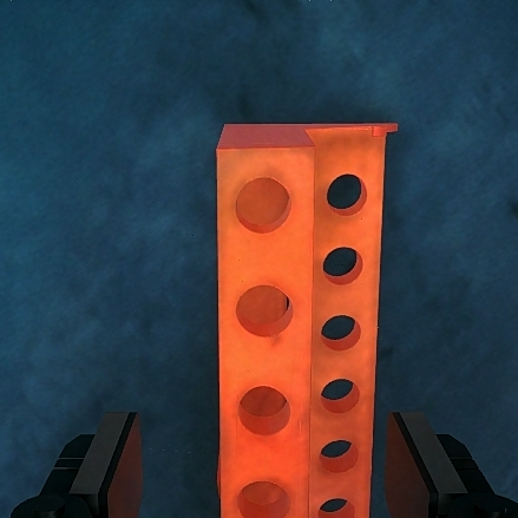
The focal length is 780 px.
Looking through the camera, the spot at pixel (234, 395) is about 7.3 inches away.
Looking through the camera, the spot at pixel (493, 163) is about 10.8 inches away.
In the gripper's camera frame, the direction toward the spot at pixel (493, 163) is up.
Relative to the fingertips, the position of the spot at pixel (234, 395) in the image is higher.
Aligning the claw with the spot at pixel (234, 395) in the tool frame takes 0.3 inches left and 0.2 inches up.
